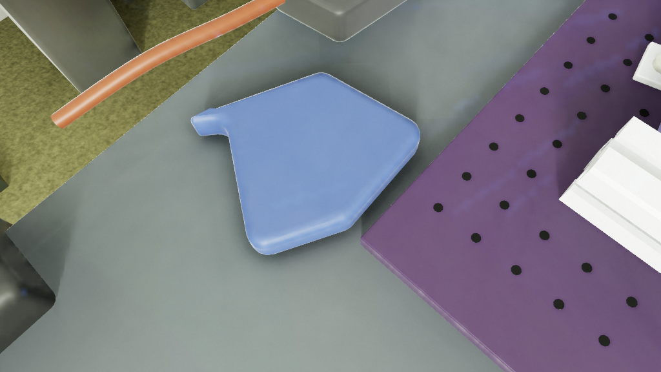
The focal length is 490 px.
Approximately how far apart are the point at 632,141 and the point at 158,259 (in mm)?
249

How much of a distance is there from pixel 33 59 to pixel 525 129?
1345 mm

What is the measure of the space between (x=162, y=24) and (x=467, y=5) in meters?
1.131

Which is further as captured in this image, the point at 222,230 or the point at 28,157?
the point at 28,157

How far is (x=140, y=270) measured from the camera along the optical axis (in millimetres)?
269

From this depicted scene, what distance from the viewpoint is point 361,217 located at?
275 millimetres

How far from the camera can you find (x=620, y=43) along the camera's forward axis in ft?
0.980

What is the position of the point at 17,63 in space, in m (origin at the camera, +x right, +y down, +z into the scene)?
(-0.803, -0.314, 1.251)

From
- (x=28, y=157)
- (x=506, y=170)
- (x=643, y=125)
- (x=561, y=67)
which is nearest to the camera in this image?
(x=643, y=125)

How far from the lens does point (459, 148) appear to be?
27.5 centimetres

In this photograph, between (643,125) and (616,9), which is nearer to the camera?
(643,125)

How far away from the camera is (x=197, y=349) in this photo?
0.251 metres

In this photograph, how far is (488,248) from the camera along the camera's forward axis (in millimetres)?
252

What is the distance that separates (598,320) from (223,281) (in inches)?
7.51

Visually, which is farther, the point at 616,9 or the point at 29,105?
the point at 29,105

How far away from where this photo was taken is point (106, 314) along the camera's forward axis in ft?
0.854

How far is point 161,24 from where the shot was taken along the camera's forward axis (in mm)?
1281

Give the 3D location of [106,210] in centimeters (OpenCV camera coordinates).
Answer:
(-13.1, 1.4, 28.4)

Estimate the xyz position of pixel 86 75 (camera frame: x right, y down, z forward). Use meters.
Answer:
(-0.577, -0.260, 1.151)

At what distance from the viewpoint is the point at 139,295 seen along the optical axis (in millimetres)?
263

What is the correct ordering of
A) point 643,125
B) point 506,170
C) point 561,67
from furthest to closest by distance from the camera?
point 561,67 > point 506,170 > point 643,125

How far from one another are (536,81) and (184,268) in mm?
231

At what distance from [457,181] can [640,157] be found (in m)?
0.087
